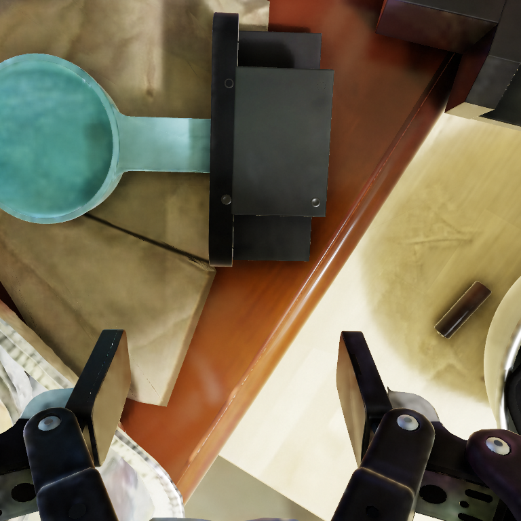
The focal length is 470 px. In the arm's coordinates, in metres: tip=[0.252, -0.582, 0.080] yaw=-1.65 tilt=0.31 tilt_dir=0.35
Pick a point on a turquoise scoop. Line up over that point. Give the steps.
Turquoise scoop: at (279, 93)
Where the gripper would land: (256, 291)
Gap right in the picture ≈ 0.013 m
Gap up in the picture ≈ 0.085 m
Picture right, in the arm's axes = (cos(yaw), sin(yaw)) = (cos(-1.65), sin(-1.65)) = (-0.079, -0.997)
Picture up, in the arm's axes = (-sin(yaw), cos(yaw)) = (0.997, -0.079)
Move = gap right × picture right + gap up × picture up = 0.013 × (-0.079, -0.997) + 0.085 × (0.997, -0.079) = (0.084, -0.020) m
Goal = tip + move = (0.252, -0.582) + (0.084, -0.020) = (0.336, -0.602) m
Length of the move = √(0.084² + (-0.020)²) = 0.086 m
Lined up already (within 0.02 m)? 0.086 ≥ 0.02, so no
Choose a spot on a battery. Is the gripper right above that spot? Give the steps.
Battery: at (479, 292)
Where the gripper would land: (256, 291)
Gap right in the picture ≈ 0.156 m
Gap up in the picture ≈ -0.030 m
Picture right, in the arm's axes = (cos(yaw), sin(yaw)) = (cos(-1.65), sin(-1.65)) = (-0.079, -0.997)
Picture up, in the arm's axes = (-sin(yaw), cos(yaw)) = (0.997, -0.079)
Move = gap right × picture right + gap up × picture up = 0.156 × (-0.079, -0.997) + (-0.030) × (0.997, -0.079) = (-0.042, -0.153) m
Goal = tip + move = (0.252, -0.582) + (-0.042, -0.153) = (0.210, -0.735) m
Length of the move = √((-0.042)² + (-0.153)²) = 0.159 m
Lined up (within 0.02 m)? 0.159 ≥ 0.02, so no
